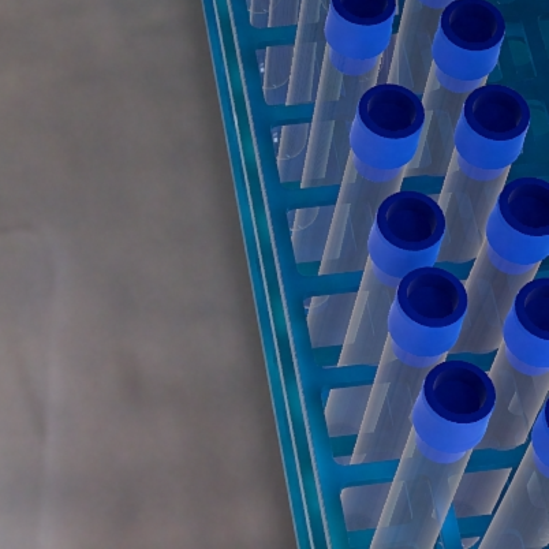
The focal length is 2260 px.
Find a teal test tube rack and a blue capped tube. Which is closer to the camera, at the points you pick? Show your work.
Teal test tube rack: at (232, 47), depth ≈ 54.8 cm
Blue capped tube: at (460, 407), depth ≈ 40.4 cm
Comparison: 40.4 < 54.8
Answer: blue capped tube
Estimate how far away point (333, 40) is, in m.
0.46
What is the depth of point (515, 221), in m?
0.42
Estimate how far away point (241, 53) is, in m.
0.51
